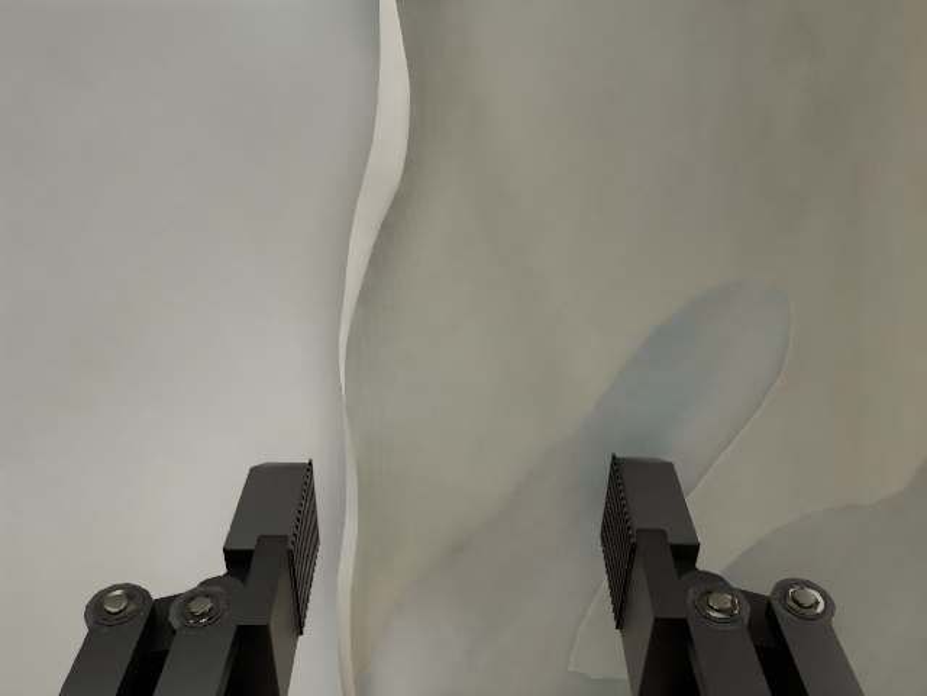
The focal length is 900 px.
sideways alignment to point (836, 218) - Right by 7.2cm
point (836, 218) z-depth - 17.3cm
sideways alignment to point (6, 519) - Left by 9.7cm
